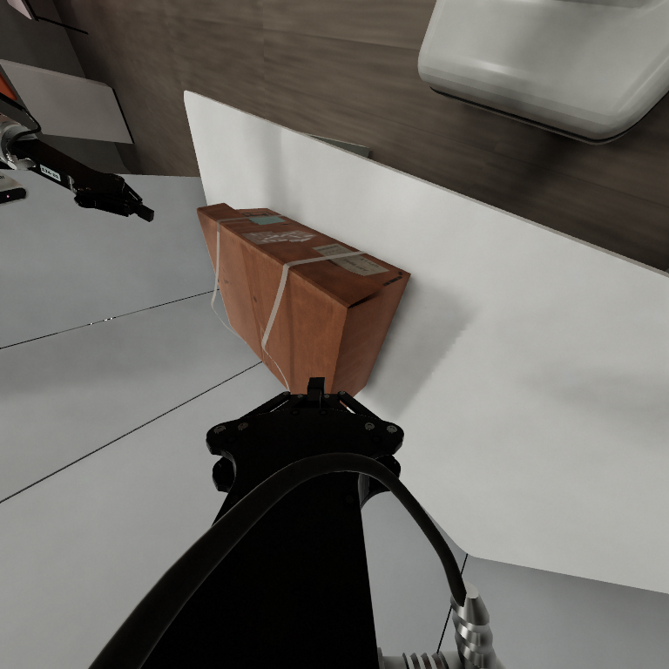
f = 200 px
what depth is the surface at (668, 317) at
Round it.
Around 6 inches
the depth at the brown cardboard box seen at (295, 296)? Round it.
Around 10 inches
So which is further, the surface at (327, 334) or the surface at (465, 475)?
The surface at (465, 475)
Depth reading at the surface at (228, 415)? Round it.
Around 25 inches
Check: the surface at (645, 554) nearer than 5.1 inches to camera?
No
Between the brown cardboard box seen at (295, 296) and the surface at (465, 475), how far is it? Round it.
Around 17 inches
